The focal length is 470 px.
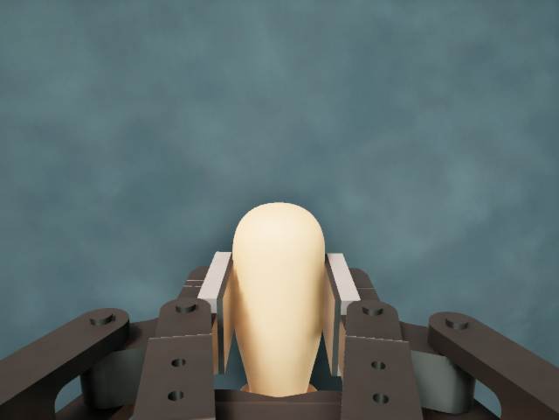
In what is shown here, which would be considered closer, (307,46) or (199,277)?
(199,277)

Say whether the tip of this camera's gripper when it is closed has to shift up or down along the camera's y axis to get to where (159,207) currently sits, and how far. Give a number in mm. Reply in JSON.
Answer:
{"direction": "up", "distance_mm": 26}

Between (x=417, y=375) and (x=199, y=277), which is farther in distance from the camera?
(x=199, y=277)

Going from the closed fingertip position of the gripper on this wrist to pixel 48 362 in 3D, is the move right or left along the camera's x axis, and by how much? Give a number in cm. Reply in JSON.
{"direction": "left", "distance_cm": 4.4}

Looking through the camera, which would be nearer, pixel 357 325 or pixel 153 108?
pixel 357 325

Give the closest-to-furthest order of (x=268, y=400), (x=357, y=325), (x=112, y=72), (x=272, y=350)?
(x=268, y=400) → (x=357, y=325) → (x=272, y=350) → (x=112, y=72)

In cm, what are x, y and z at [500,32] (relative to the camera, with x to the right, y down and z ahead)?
(8.0, -6.4, 17.1)

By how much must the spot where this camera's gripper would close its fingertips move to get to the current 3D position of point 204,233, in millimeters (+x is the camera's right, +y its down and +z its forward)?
(-26, -17, 16)

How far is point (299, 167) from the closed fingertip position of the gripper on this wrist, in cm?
4.4

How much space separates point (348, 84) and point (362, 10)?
0.03m

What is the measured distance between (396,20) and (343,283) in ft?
0.32

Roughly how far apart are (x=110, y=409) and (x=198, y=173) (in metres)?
0.08

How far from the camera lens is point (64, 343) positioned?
0.10m

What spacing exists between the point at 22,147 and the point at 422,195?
14.1cm

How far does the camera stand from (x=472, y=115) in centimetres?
17.4

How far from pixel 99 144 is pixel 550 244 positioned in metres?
0.17

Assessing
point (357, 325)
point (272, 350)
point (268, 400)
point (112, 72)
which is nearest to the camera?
point (268, 400)

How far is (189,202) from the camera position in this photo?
16.6 centimetres

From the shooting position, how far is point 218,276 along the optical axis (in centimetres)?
13.3

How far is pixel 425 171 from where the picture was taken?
0.17m

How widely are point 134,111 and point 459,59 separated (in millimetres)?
117

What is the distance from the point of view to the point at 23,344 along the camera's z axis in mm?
165

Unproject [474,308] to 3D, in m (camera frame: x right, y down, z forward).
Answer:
(0.076, 0.038, 0.183)

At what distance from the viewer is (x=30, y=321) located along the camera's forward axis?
0.16 m

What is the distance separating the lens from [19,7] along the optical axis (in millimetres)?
152

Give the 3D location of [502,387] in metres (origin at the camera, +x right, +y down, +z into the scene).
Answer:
(0.042, 0.033, 0.089)

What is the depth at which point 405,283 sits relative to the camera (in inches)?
7.02
